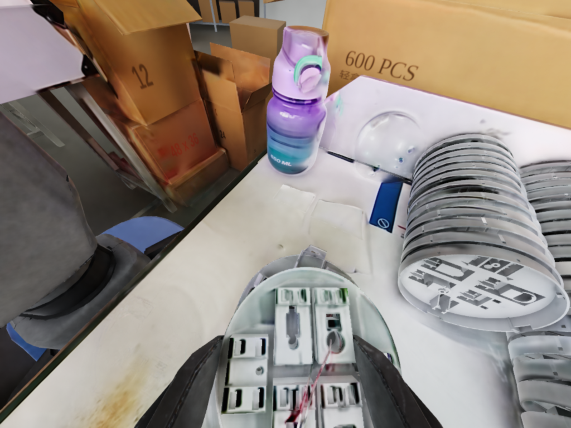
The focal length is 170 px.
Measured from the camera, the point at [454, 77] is 265 mm away.
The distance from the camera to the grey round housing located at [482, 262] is 148 mm.
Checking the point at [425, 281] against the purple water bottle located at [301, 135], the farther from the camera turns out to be the purple water bottle located at [301, 135].
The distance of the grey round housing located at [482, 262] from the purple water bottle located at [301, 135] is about 230 mm.
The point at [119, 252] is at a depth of 255 mm.
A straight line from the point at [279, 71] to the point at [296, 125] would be 61 mm long.
